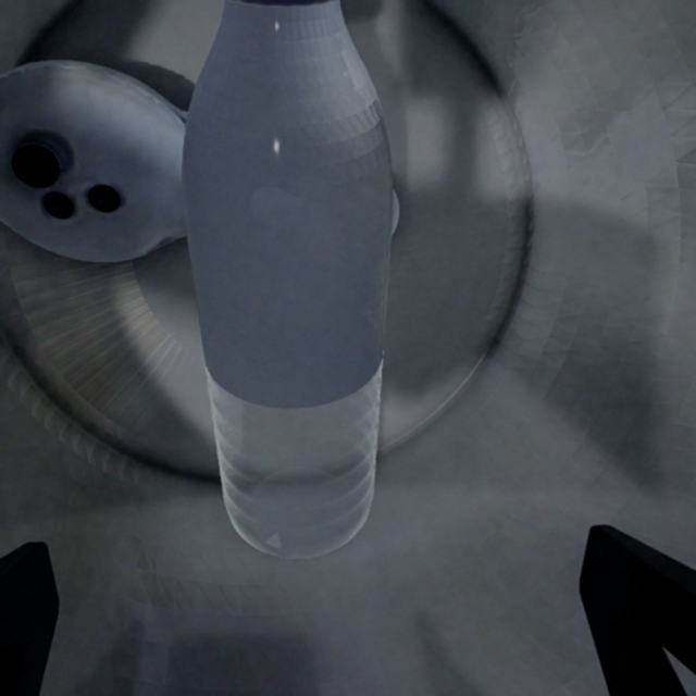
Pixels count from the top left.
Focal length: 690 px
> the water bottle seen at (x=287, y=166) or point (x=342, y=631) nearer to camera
The water bottle seen at (x=287, y=166), it seems.
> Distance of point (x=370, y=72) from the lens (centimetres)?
26 cm.
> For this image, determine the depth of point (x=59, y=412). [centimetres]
28 cm from the camera.
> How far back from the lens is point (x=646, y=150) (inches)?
I'd estimate 8 in.
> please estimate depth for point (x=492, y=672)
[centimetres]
Approximately 20 cm.
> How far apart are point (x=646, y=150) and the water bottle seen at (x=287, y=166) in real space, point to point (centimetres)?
It's about 11 cm.
